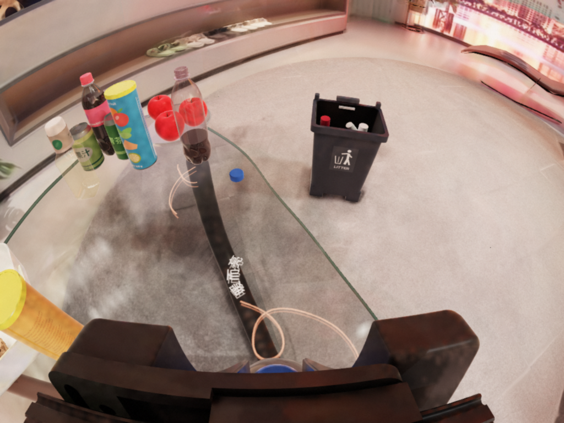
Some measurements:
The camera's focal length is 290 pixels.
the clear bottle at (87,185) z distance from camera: 530 mm
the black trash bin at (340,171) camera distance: 974 mm
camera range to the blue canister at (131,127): 536 mm
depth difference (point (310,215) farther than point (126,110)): 531 mm
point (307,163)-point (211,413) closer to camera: Point (211,413)
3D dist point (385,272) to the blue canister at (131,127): 817 mm
